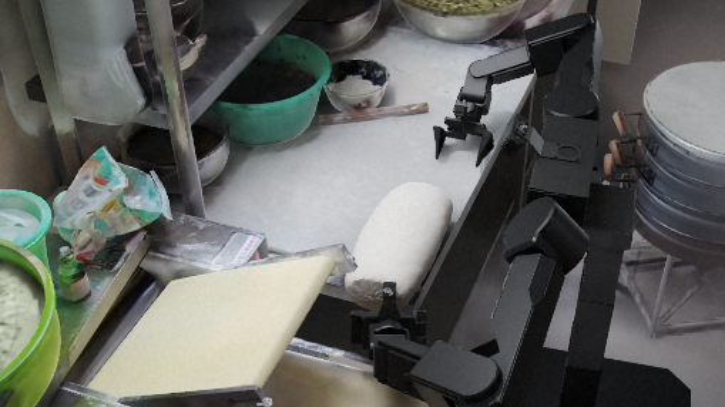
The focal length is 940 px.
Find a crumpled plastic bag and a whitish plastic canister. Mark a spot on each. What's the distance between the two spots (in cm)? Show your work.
Crumpled plastic bag: at (120, 187), depth ~ 174.7 cm
Whitish plastic canister: at (77, 41), depth ~ 173.5 cm
Offset in the image plane ~ 27.7 cm
Depth offset = 174.7 - 173.5 = 1.2 cm
Straight-line distance = sqrt(offset in the image plane**2 + depth offset**2) = sqrt(27.7**2 + 1.2**2) = 27.7 cm
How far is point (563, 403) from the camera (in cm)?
220.0
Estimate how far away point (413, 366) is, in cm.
158.8
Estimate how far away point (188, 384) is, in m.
1.552
